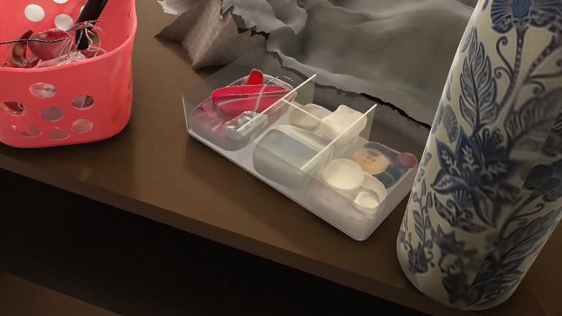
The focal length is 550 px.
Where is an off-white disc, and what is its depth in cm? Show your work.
Location: (342, 170)
Edges: (321, 174), (364, 174)
Size in pixels = 364 - 321 = 43 px
True size ≈ 2.8 cm
Depth = focal length × true size / size in pixels = 550 × 2.8 / 43 = 35.8 cm
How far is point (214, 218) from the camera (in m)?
0.35
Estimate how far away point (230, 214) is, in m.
0.36
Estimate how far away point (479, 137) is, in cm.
23.5
